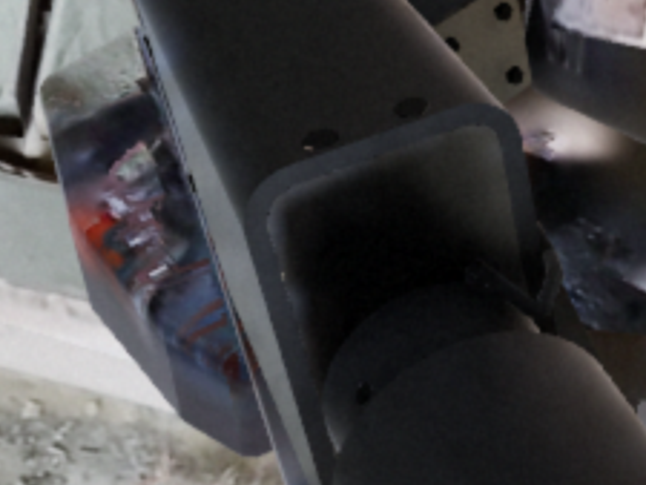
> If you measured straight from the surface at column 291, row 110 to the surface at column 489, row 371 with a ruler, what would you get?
About 5.1 centimetres
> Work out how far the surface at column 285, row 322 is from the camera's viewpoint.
About 25.8 centimetres
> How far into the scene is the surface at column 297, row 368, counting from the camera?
About 26.3 centimetres
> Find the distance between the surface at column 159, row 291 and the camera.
About 62.7 centimetres
